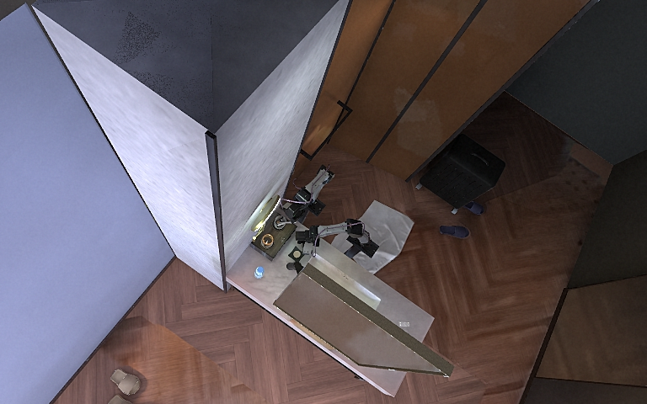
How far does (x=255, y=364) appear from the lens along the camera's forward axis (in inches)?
126.36

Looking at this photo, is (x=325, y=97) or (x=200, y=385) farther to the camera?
(x=200, y=385)

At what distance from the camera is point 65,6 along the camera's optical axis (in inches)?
36.19

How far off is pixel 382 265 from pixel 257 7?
2.922 meters

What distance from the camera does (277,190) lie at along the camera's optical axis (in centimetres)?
228.5

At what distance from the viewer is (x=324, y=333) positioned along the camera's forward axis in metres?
2.204

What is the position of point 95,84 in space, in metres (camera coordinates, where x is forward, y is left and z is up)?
(1.081, 0.588, 0.303)

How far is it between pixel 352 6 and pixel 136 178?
1.156m

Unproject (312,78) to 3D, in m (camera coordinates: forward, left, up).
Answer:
(1.376, 0.035, 0.405)

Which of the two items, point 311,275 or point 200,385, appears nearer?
point 311,275

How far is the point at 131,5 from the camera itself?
37.57 inches

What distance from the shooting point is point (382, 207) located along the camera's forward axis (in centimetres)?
385.5

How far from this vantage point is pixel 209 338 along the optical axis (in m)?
3.201

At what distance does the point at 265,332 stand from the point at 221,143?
8.562 feet

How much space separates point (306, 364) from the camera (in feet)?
10.775

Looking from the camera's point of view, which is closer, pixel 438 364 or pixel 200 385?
pixel 438 364

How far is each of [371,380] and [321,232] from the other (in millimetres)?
979
